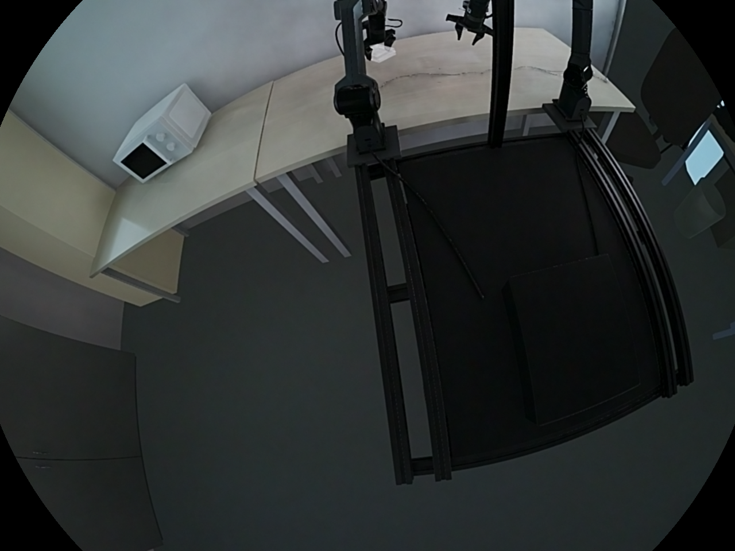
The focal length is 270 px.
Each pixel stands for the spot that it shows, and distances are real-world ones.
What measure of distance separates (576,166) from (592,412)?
0.582 m

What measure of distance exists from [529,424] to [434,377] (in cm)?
21.1

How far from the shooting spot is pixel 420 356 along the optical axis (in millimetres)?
468

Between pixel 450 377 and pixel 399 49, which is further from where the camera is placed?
pixel 399 49

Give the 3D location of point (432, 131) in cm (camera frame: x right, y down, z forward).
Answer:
(39.6, -88.2, 148.5)

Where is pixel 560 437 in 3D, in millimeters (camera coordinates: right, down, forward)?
(370, 311, 368)

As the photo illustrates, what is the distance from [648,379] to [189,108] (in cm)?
181.1

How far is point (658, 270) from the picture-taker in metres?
0.378

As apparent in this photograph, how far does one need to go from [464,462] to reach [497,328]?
0.267 metres

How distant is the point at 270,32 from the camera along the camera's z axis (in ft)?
2.584

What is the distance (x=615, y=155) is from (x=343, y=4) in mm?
1208

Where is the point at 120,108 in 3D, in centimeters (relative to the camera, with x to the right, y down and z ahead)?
(-131.8, -89.2, 82.5)

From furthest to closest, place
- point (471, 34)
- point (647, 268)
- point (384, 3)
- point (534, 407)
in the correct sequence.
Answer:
1. point (471, 34)
2. point (384, 3)
3. point (647, 268)
4. point (534, 407)

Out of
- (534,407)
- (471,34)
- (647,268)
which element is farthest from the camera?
(471,34)

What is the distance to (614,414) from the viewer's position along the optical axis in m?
0.341

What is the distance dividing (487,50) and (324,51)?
70.5 cm

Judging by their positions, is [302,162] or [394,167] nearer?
[394,167]

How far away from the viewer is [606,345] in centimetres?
33.5

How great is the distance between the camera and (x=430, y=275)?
538 mm

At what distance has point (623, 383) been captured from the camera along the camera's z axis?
11.84 inches

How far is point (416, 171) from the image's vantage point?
63.1cm

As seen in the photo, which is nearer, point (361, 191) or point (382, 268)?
point (382, 268)

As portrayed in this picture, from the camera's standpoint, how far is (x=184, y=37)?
0.666 m
